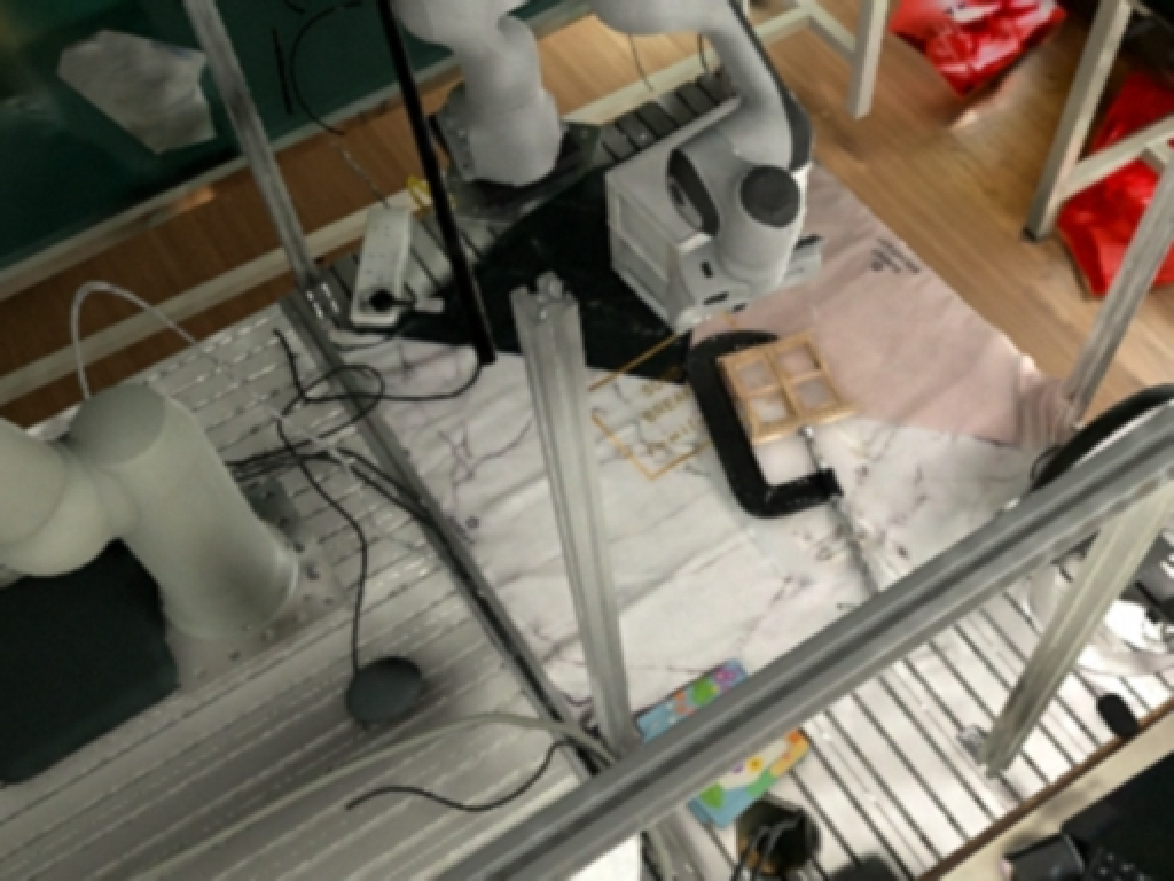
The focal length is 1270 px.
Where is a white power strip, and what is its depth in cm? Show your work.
Position in the image: (384, 260)
Edge pixels: (360, 263), (405, 270)
Size in pixels = √((405 - 360)² + (270 - 263)²) = 46 px
Actual size ≈ 6.9 cm
Depth = focal length × actual size / size in pixels = 1270 × 6.9 / 46 = 190.5 cm
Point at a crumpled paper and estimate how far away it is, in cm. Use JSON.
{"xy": [186, 102], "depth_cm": 211.6}
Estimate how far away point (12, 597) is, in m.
1.56
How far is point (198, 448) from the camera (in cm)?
130.7
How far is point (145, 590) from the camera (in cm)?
156.8
